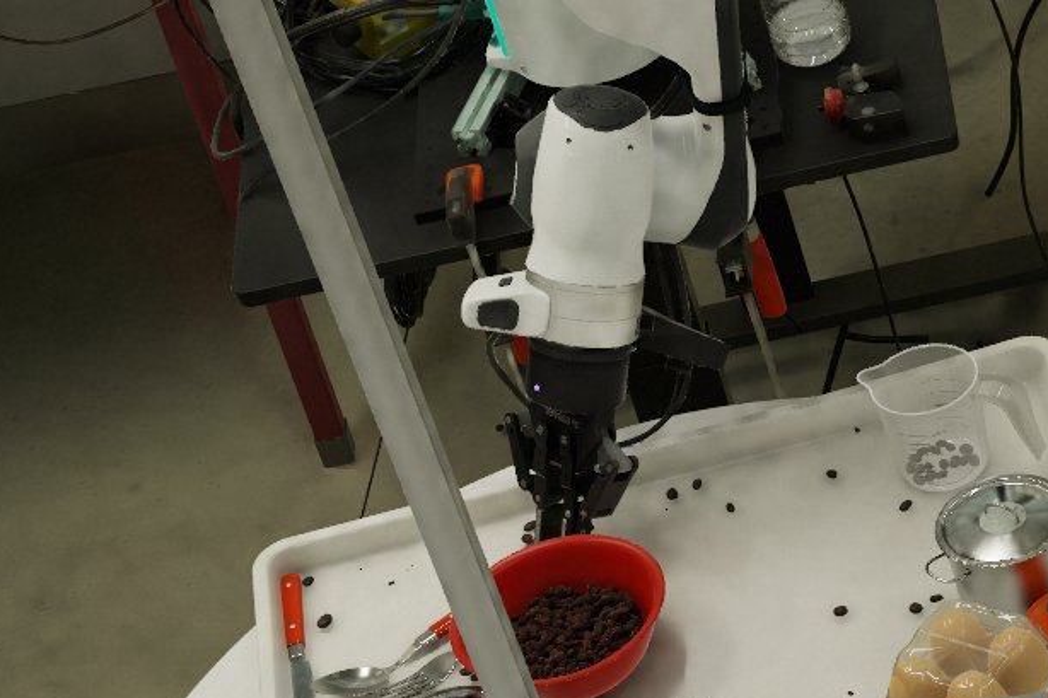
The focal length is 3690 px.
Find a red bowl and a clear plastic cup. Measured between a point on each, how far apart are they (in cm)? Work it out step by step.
Red bowl: pixel (579, 572), depth: about 276.7 cm
Clear plastic cup: pixel (925, 412), depth: about 272.3 cm
Difference in the image plane: about 28.4 cm
Depth difference = 276.7 - 272.3 = 4.4 cm
Total distance = sqrt(difference in the image plane^2 + depth difference^2) = sqrt(28.4^2 + 4.4^2) = 28.7 cm
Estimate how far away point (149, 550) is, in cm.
417.2
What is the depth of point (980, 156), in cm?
436.1
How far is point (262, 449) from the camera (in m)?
4.26
